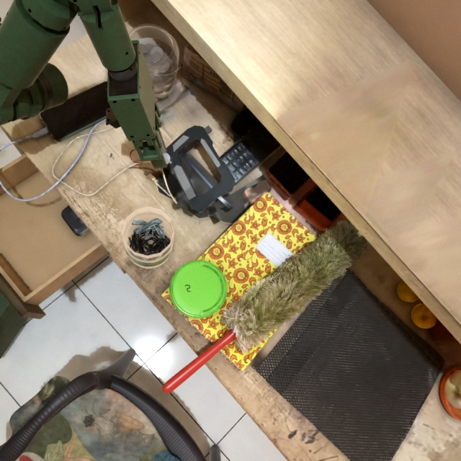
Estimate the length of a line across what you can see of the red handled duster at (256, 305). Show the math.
Real size ~ 9.2 cm
Endpoints: (245, 292), (276, 329)
Size in the image = sqrt((276 - 245)**2 + (329 - 292)**2) = 48 px
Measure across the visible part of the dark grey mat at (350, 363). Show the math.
Real size ~ 32.5 cm
Endpoints: (299, 316), (413, 423)
Size in the image = sqrt((413 - 299)**2 + (423 - 316)**2) = 156 px
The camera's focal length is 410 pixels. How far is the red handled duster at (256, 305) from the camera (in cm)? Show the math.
Depth = focal length * real size / size in the image = 410 * 9.2 / 48 = 78.6 cm
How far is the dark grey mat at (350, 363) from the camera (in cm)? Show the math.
Depth = focal length * real size / size in the image = 410 * 32.5 / 156 = 85.4 cm
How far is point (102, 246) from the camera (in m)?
0.92
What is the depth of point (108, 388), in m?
1.08
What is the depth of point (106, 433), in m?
1.03
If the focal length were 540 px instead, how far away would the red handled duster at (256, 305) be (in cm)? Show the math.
Depth = focal length * real size / size in the image = 540 * 9.2 / 48 = 103.5 cm
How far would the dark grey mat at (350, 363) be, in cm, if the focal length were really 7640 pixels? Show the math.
Depth = focal length * real size / size in the image = 7640 * 32.5 / 156 = 1591.7 cm
